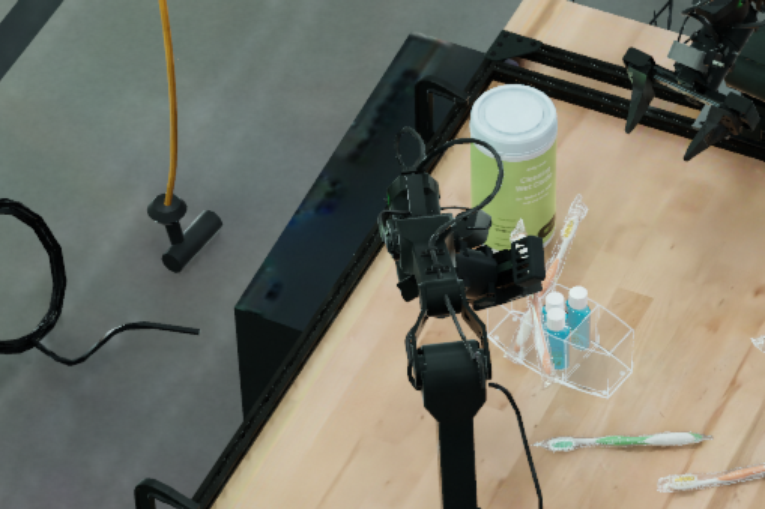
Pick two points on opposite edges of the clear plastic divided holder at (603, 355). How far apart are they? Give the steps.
Physical size ≈ 10.7 cm
Edge pixels: (564, 384), (618, 316)
Apparent size = √((618 − 564)² + (384 − 316)²) = 87 px
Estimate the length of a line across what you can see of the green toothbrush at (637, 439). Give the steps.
Physical size ≈ 21.7 cm
Edge pixels: (532, 444), (713, 437)
Apparent size = √((713 − 532)² + (444 − 437)²) = 181 px
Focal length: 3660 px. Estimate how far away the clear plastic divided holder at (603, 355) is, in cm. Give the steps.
Distance = focal length × physical size ÷ apparent size = 3660 × 10.7 ÷ 87 = 450.1 cm
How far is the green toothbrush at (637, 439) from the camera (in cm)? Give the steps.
Distance = focal length × physical size ÷ apparent size = 3660 × 21.7 ÷ 181 = 438.8 cm
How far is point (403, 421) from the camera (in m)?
4.444
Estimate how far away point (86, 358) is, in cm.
561.9
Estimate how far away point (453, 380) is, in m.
3.948
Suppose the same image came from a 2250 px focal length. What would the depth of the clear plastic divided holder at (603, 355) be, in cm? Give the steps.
Distance = focal length × physical size ÷ apparent size = 2250 × 10.7 ÷ 87 = 276.7 cm
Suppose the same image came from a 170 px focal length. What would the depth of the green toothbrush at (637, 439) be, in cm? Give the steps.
Distance = focal length × physical size ÷ apparent size = 170 × 21.7 ÷ 181 = 20.4 cm
